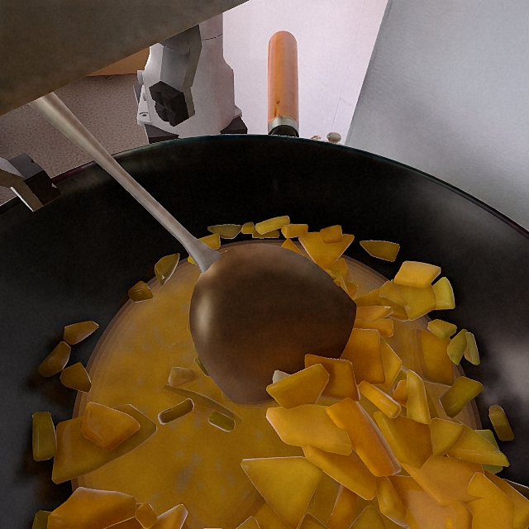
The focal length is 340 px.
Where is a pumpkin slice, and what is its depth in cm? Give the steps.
Position in the image: (107, 434)
Opposite edges: (102, 447), (115, 410)
Span in the image = √((115 - 102)² + (447 - 410)²) = 39 px
True span ≈ 1.8 cm
Distance = focal length · true span / span in the image = 340 · 1.8 / 39 = 15.7 cm
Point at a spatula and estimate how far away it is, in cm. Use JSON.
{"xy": [246, 309], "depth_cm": 18.4}
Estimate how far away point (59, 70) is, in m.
0.122
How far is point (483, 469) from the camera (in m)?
0.171
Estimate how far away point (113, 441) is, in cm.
16.1
